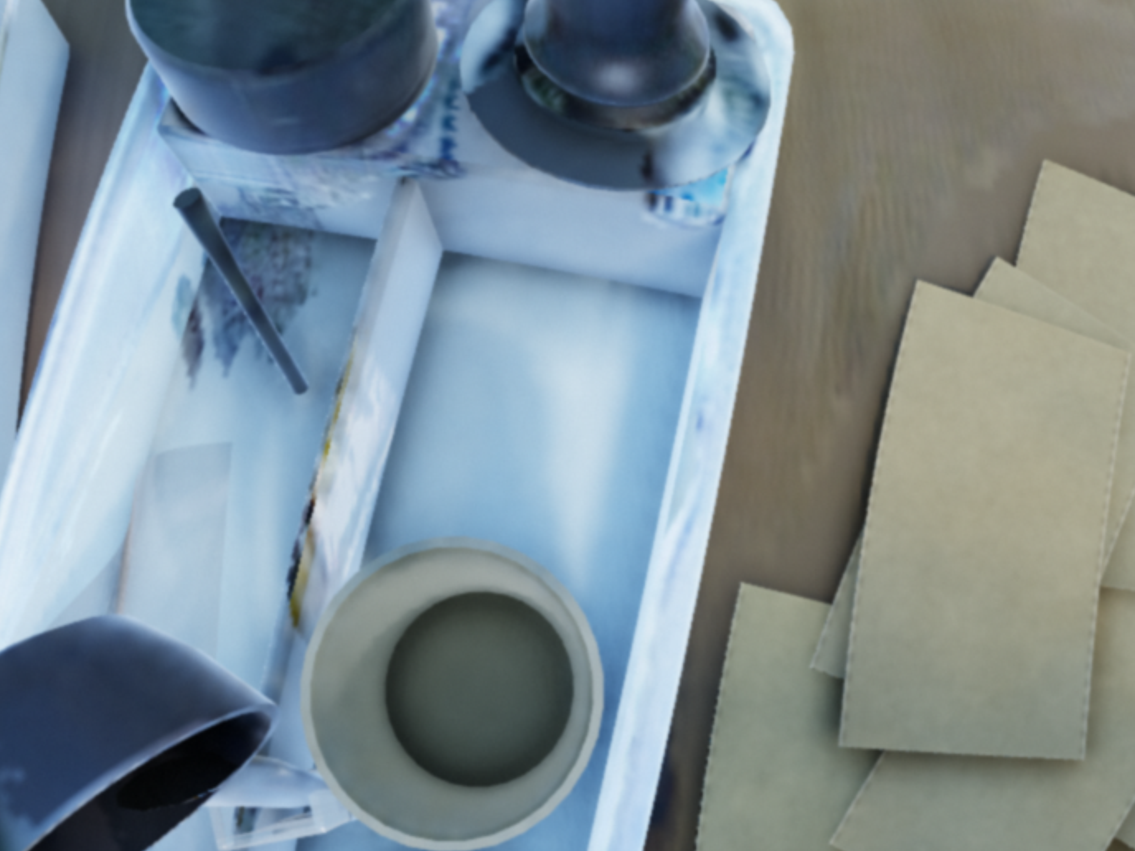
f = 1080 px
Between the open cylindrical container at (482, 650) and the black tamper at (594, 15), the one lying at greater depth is the open cylindrical container.
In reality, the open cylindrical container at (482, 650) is 5.3 cm wide.
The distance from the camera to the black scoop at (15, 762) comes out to 9.6 cm.
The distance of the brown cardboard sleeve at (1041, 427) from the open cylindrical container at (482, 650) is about 14.9 cm.
